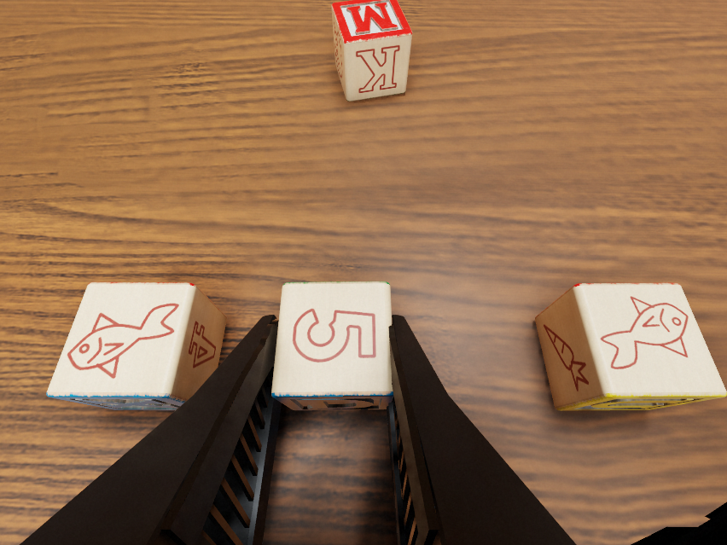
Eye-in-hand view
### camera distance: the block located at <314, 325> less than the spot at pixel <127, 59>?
yes

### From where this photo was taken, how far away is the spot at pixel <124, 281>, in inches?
roughly 5.4 in

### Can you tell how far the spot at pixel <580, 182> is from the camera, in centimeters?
roughly 15.7 cm

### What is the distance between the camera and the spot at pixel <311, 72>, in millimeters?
roughly 188 mm

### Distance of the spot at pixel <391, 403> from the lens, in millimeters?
roughly 101 mm

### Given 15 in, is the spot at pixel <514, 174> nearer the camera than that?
yes

